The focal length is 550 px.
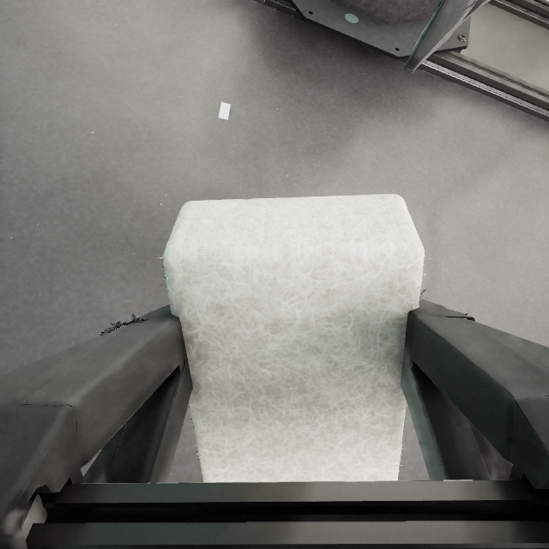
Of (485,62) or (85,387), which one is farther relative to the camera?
(485,62)

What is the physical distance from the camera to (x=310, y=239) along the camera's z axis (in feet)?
0.40

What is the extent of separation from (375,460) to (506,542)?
0.09m

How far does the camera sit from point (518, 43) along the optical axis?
0.62m

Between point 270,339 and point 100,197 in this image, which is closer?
point 270,339

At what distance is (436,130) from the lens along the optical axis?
50.0 cm

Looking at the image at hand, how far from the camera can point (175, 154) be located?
15.85 inches

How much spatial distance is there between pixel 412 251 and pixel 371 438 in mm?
58

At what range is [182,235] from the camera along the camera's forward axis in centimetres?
12.6

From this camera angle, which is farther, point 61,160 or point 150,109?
point 150,109

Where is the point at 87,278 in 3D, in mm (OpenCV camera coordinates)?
(-114, 2, 337)

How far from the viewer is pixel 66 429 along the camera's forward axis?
0.252ft

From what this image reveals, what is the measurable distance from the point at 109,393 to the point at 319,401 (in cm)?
6.6

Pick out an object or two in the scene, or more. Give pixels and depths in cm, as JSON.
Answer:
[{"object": "white sponge", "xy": [267, 379], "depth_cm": 13.9}]

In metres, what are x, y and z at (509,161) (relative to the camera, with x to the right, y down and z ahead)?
(0.218, -0.104, 0.509)

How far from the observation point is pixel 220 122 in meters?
0.43

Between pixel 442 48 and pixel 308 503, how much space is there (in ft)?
1.61

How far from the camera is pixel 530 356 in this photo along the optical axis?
0.09 metres
